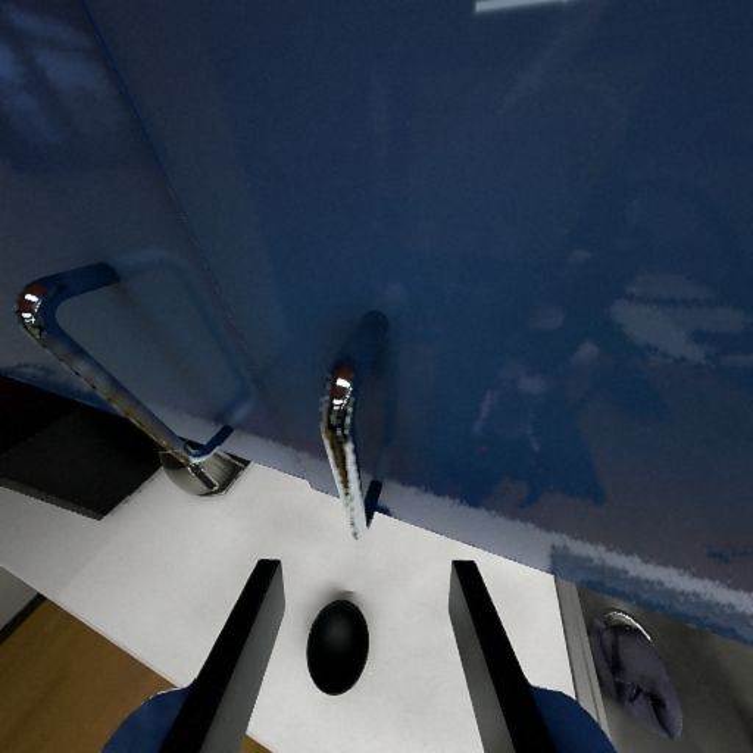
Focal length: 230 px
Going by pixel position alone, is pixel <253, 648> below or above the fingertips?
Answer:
below
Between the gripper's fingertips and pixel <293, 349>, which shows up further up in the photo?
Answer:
pixel <293, 349>
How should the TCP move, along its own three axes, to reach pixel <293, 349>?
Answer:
left: 25 millimetres, up: 75 millimetres and forward: 12 millimetres
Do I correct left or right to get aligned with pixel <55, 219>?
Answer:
left
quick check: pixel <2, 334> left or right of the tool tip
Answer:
left
